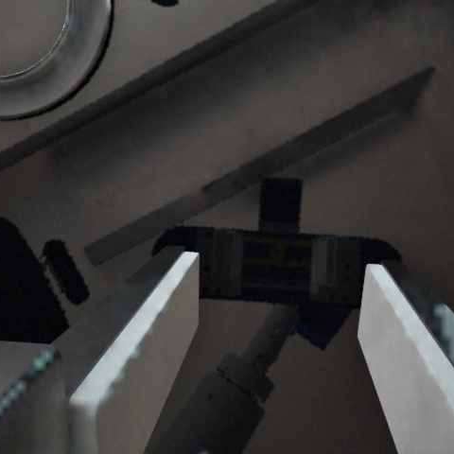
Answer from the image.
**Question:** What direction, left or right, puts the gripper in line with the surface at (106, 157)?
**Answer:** Left

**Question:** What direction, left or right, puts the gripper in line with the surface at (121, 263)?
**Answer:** Left

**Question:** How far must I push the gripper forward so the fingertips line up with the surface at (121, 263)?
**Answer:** 3.1 cm

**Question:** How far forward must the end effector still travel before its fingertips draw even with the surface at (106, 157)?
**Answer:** 3.7 cm

